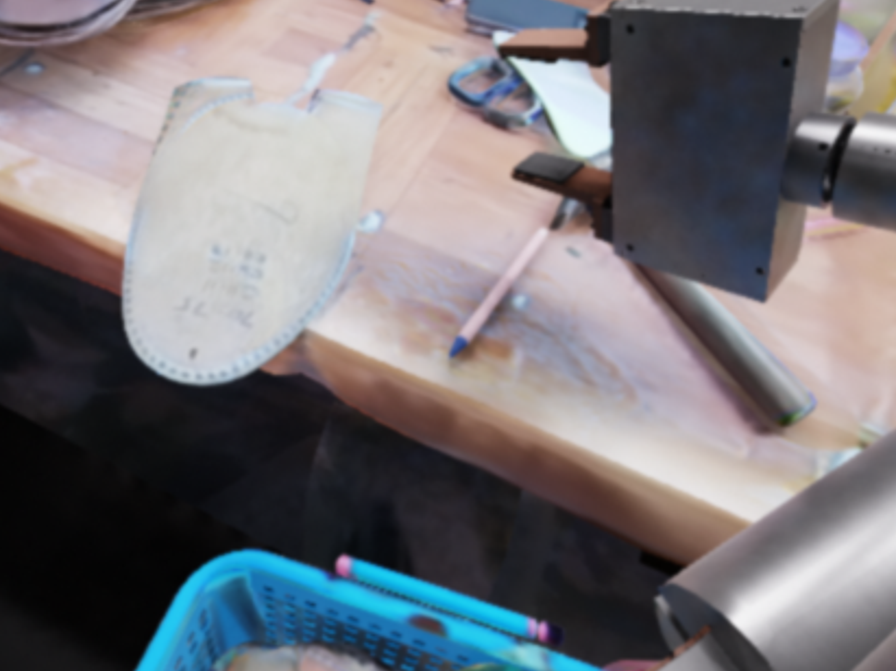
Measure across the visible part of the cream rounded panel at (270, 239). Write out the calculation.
True size ≈ 15.4 cm
Endpoints: (135, 210), (350, 256)
Apparent size = sqrt((350 - 135)^2 + (256 - 210)^2) = 220 px
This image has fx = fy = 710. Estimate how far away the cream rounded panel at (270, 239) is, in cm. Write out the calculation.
Depth = focal length * true size / apparent size = 710 * 15.4 / 220 = 49.7 cm
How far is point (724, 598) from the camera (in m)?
0.19
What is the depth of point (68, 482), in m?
0.74
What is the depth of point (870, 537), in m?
0.19
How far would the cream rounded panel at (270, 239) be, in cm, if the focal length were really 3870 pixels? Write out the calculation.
Depth = focal length * true size / apparent size = 3870 * 15.4 / 220 = 270.9 cm
